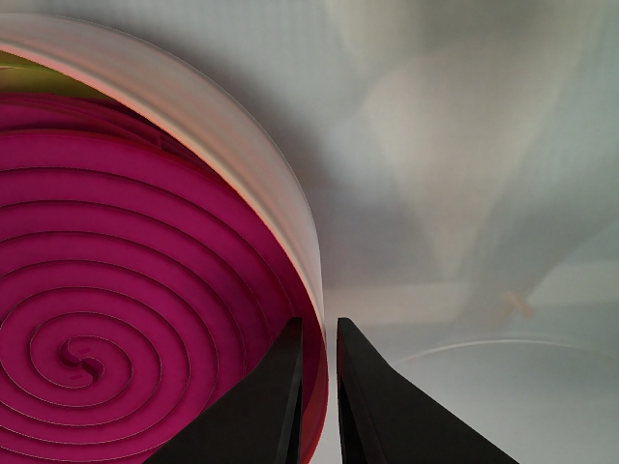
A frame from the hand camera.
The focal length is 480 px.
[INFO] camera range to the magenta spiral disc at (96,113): 110 millimetres
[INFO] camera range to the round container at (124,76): 93 millimetres
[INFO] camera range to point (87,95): 131 millimetres
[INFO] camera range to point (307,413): 136 millimetres
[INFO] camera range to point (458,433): 66 millimetres
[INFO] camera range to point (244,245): 111 millimetres
